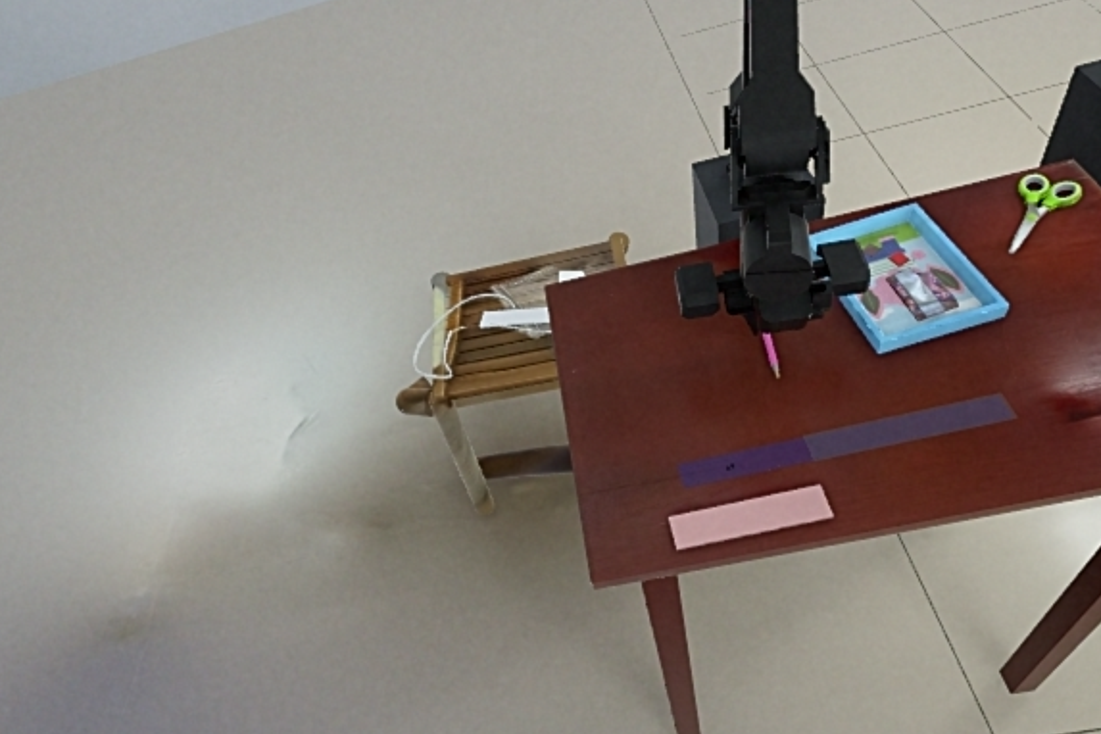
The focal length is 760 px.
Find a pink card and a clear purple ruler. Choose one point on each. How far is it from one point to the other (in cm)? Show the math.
Pink card: at (800, 506), depth ≈ 73.0 cm
Clear purple ruler: at (884, 433), depth ≈ 75.6 cm
Gap across the image ≈ 11.7 cm
Depth gap = 75.6 - 73.0 = 2.6 cm
Distance = sqrt(gap across the image^2 + depth gap^2) = sqrt(11.7^2 + 2.6^2) = 12.0 cm
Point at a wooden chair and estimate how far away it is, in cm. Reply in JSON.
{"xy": [527, 366], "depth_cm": 139.7}
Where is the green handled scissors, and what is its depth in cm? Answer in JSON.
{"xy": [1048, 191], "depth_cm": 89.1}
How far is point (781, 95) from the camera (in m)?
0.641
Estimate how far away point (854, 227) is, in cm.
91.6
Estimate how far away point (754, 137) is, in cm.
64.3
